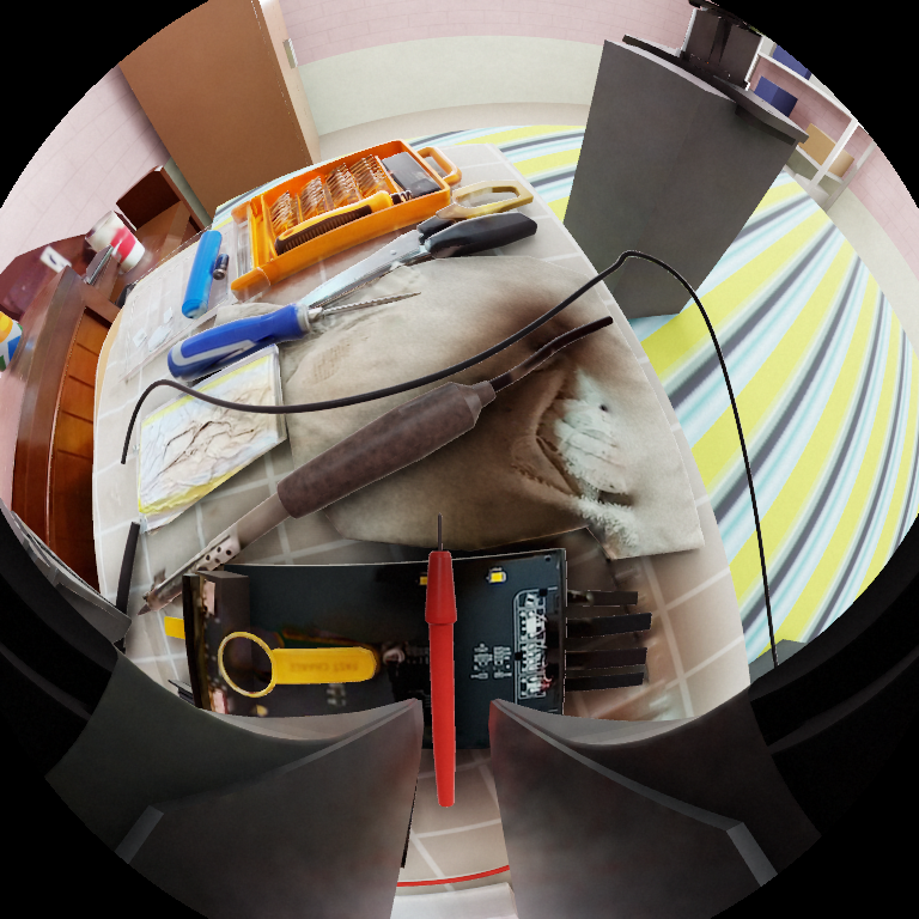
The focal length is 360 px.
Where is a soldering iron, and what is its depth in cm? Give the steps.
Pixel: (394, 439)
Edge pixels: (354, 432), (381, 478)
Span in the image = sqrt((381 - 354)**2 + (478 - 432)**2) = 53 px
Actual span ~ 2.0 cm
Distance = focal length * actual span / span in the image = 360 * 2.0 / 53 = 13.6 cm
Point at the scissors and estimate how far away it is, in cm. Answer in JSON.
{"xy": [490, 219], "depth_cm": 16.6}
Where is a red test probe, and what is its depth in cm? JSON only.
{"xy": [437, 594], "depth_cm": 10.7}
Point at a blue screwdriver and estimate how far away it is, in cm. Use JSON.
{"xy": [198, 350], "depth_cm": 13.9}
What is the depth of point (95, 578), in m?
0.232
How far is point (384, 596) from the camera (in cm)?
11.4
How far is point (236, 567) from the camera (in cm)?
11.7
